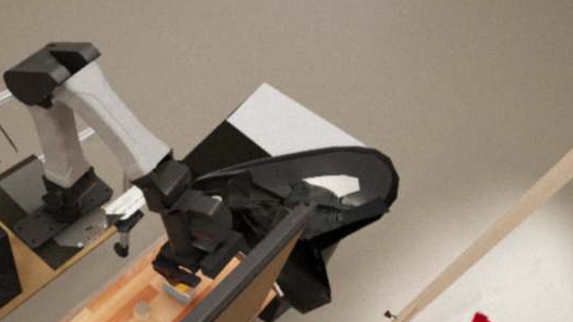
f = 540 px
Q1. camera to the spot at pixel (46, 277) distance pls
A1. roughly 1.42 m

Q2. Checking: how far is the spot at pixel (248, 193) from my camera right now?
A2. roughly 1.31 m

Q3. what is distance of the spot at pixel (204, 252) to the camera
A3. roughly 0.95 m

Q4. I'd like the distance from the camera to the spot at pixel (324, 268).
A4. roughly 1.35 m

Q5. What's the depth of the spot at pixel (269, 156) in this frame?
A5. roughly 1.47 m

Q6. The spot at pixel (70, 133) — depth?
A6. roughly 0.91 m

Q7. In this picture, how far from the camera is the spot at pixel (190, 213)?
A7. roughly 0.87 m

